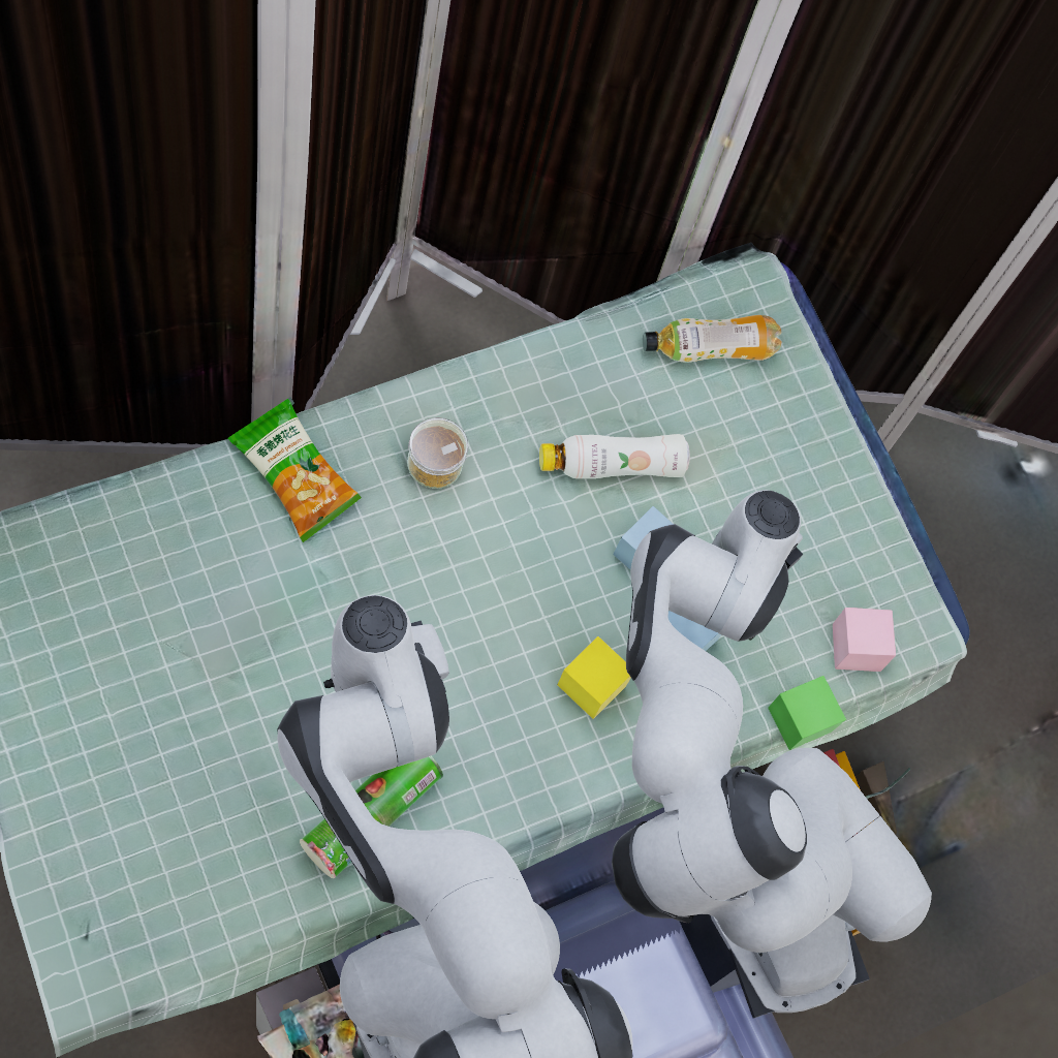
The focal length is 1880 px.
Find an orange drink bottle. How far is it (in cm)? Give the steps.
Pixel: (680, 338)
Edge pixels: (658, 340), (776, 337)
Size in pixels = sqrt((776 - 658)^2 + (340 - 337)^2) = 118 px
Real size ≈ 18.1 cm
Distance = focal length * real size / size in pixels = 1880 * 18.1 / 118 = 288.4 cm
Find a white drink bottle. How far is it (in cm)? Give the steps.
Pixel: (630, 456)
Edge pixels: (555, 457), (690, 455)
Size in pixels = sqrt((690 - 555)^2 + (457 - 455)^2) = 135 px
Real size ≈ 19.7 cm
Distance = focal length * real size / size in pixels = 1880 * 19.7 / 135 = 274.3 cm
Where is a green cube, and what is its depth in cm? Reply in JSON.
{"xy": [795, 707], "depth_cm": 261.4}
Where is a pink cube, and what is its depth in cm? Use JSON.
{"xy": [864, 644], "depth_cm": 266.4}
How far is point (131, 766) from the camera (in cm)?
252.8
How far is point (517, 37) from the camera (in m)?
2.85
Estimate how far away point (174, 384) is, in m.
3.03
